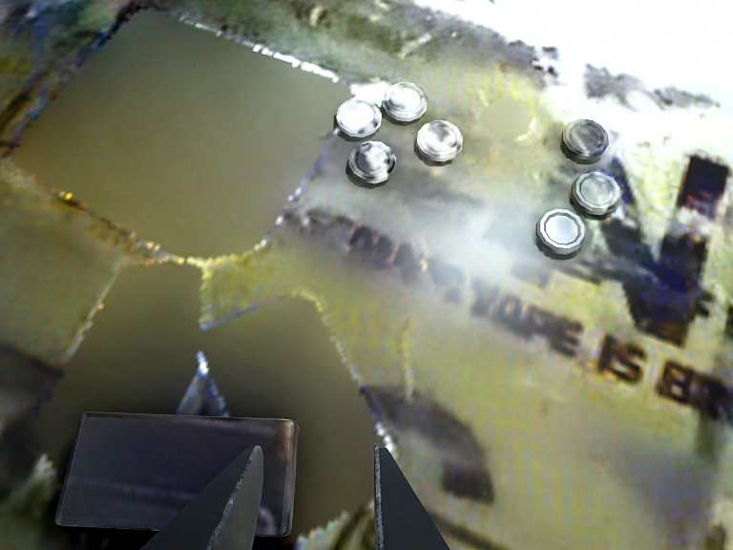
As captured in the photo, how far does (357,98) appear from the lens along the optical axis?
13.6 centimetres

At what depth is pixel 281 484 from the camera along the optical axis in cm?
9.9

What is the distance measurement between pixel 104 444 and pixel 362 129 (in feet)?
0.270

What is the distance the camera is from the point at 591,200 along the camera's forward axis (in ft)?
0.415

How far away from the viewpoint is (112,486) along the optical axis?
0.099 meters

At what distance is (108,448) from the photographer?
10.2cm

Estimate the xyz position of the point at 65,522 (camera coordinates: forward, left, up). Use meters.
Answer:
(0.097, 0.050, -0.041)

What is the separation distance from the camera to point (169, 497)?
99mm

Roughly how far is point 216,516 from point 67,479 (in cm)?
5.4

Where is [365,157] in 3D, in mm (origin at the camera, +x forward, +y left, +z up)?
(131, 0, 26)

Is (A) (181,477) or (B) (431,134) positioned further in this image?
(B) (431,134)

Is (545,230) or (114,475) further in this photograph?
(545,230)

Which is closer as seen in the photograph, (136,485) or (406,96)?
(136,485)

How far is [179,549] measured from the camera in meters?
0.054

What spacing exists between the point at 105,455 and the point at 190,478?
0.015 meters

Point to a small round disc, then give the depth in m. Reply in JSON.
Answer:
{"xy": [561, 240], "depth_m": 0.123}

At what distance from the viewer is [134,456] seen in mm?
101
